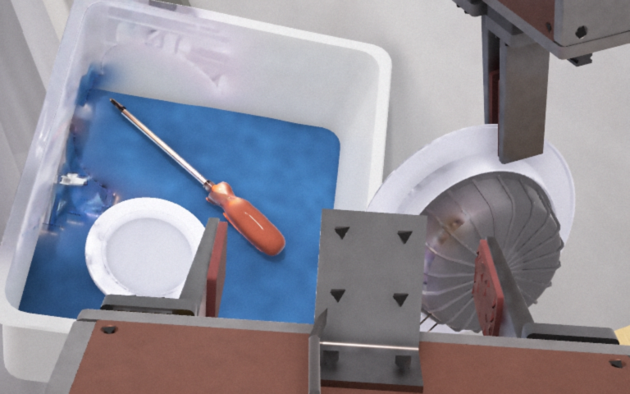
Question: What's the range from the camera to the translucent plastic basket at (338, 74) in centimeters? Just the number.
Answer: 117.6

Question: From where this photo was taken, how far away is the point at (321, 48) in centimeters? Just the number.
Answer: 114.3

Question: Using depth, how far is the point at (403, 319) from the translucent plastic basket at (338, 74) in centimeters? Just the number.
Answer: 90.5

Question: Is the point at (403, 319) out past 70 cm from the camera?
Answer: no

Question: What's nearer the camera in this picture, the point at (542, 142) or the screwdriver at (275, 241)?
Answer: point at (542, 142)

